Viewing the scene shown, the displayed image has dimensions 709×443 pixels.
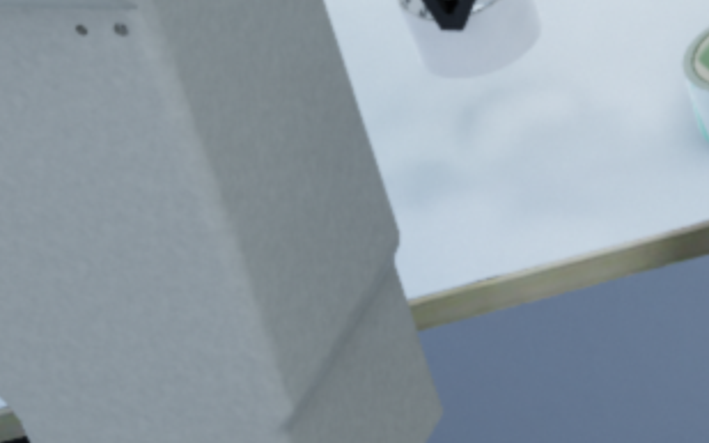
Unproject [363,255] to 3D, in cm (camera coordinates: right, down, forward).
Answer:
(0.5, 1.8, 228.2)

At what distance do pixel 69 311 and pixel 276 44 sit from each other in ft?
0.590

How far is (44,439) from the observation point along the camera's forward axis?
7.577ft

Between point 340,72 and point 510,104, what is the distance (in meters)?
0.543

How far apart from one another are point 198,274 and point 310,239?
0.079 m

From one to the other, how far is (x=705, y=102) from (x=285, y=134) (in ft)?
1.726

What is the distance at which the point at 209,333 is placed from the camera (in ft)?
7.225

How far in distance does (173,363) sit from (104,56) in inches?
7.90

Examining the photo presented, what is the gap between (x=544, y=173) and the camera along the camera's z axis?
2.711 metres

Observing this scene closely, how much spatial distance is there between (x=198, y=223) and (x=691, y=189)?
0.579 meters

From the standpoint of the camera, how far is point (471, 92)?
2805 mm

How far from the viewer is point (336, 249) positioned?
225.4 cm

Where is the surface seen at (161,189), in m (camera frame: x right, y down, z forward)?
(-0.096, -0.016, 2.147)

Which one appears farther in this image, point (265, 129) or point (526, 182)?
point (526, 182)

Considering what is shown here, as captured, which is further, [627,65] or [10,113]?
[627,65]

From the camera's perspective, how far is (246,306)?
2.181m

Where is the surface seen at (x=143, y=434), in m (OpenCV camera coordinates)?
(-0.112, 0.113, 2.274)

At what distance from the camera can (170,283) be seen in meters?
2.189

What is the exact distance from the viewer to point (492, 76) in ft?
9.230

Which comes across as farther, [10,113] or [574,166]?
[574,166]

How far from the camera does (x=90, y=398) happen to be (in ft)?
7.455
